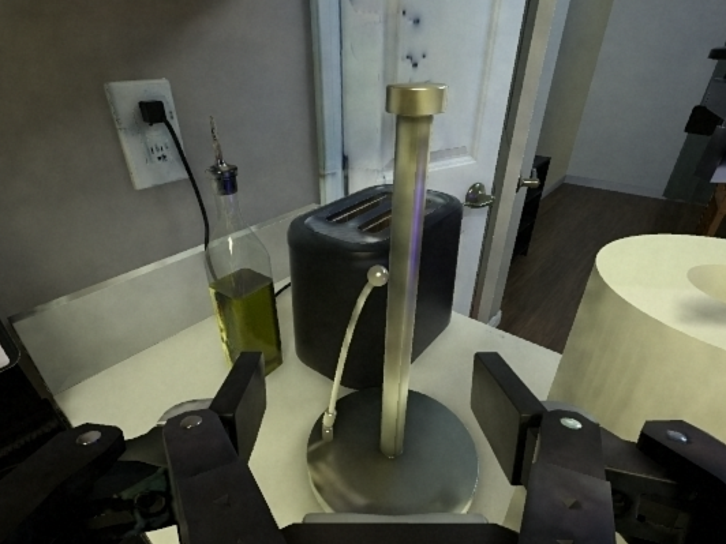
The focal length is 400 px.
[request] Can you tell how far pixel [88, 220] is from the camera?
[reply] The range from the camera to pixel [88, 220] is 47.0 cm.
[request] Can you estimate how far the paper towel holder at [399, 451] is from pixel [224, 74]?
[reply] A straight line from pixel [224, 74] to the paper towel holder at [399, 451] would be 53.2 cm long.
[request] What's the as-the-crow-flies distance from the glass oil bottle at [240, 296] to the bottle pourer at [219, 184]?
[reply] Measured in 3D, the distance from the glass oil bottle at [240, 296] to the bottle pourer at [219, 184] is 11.8 cm.
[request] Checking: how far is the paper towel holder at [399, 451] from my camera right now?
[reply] The camera is separated from the paper towel holder at [399, 451] by 38.2 cm.
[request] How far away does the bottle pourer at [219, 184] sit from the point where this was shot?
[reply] The z-distance from the camera to the bottle pourer at [219, 184] is 38.6 cm.
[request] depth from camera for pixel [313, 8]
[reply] Pixel [313, 8] lies at roughly 63.0 cm from the camera.
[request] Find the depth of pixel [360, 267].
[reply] Pixel [360, 267] has a depth from the camera of 39.7 cm.
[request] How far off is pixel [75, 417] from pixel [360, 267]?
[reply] Measured point to point, pixel [360, 267] and pixel [75, 417] are 37.4 cm apart.
